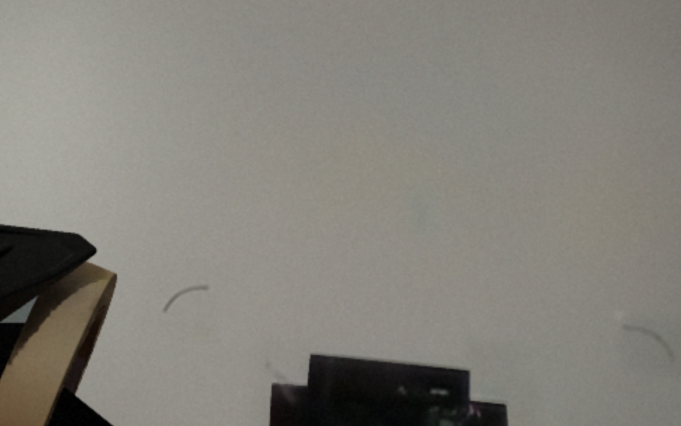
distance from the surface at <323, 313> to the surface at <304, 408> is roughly 7.6 cm
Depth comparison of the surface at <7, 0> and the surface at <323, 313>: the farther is the surface at <7, 0>.
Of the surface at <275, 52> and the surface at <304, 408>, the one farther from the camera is the surface at <275, 52>.
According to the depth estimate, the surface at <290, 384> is 103.7 cm from the camera.
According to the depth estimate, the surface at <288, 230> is 112.4 cm from the camera.
